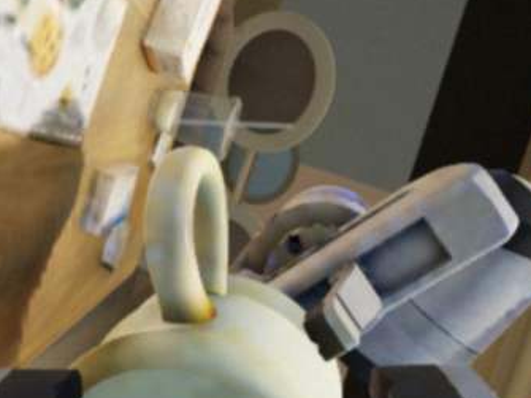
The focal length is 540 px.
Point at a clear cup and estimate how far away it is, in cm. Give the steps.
Location: (189, 116)
Edges: (179, 140), (195, 92)
Size in pixels = √((195 − 179)² + (140 − 92)²) = 51 px
Actual size ≈ 7.1 cm
Depth = focal length × actual size ÷ size in pixels = 540 × 7.1 ÷ 51 = 75.2 cm
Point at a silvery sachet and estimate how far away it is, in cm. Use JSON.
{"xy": [121, 230], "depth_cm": 79.0}
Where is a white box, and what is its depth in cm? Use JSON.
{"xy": [194, 2], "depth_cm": 62.8}
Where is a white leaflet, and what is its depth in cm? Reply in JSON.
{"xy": [2, 88], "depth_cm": 36.9}
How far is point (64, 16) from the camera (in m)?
0.42
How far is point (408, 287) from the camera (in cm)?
24.3
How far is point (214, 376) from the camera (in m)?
0.16
